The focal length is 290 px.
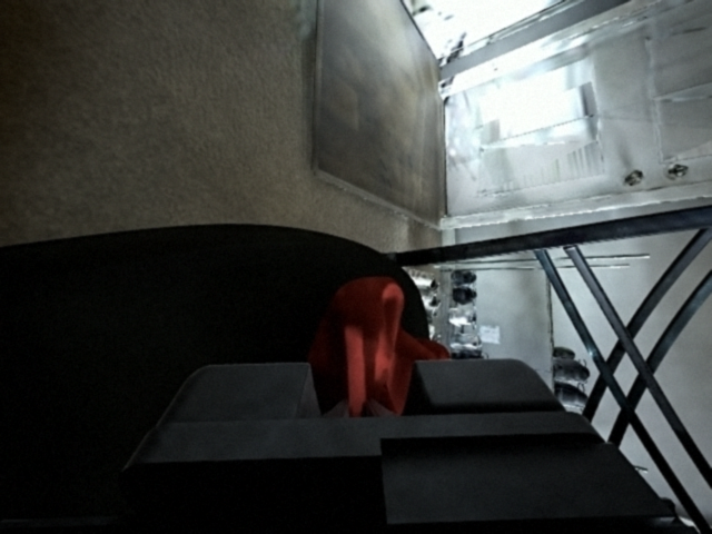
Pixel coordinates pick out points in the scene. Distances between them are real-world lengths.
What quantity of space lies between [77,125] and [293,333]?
56.9cm

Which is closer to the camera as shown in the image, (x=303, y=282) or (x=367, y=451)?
(x=367, y=451)

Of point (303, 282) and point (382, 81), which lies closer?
point (303, 282)

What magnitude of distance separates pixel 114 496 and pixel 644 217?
521mm

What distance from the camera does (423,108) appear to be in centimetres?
179.8

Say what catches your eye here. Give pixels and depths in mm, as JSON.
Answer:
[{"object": "dark grey rounded block", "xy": [567, 366], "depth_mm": 1213}, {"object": "grey trainer", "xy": [457, 278], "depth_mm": 1584}]

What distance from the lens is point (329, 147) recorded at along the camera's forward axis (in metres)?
1.028

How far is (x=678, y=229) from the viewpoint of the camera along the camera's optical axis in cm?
32.8

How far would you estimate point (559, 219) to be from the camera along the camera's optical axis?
161.6cm

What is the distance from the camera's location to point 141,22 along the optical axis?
0.572m

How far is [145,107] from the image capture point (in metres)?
0.569

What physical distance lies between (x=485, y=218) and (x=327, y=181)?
1182 millimetres

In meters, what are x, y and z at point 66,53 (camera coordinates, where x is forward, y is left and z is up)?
(0.480, 0.479, 0.352)

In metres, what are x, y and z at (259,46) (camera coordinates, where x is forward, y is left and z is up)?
(0.803, 0.266, 0.611)

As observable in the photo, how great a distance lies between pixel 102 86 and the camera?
0.517 metres

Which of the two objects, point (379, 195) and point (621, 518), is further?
point (379, 195)

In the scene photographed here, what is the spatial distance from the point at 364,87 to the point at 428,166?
0.734 meters

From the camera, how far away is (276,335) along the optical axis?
0.217 m
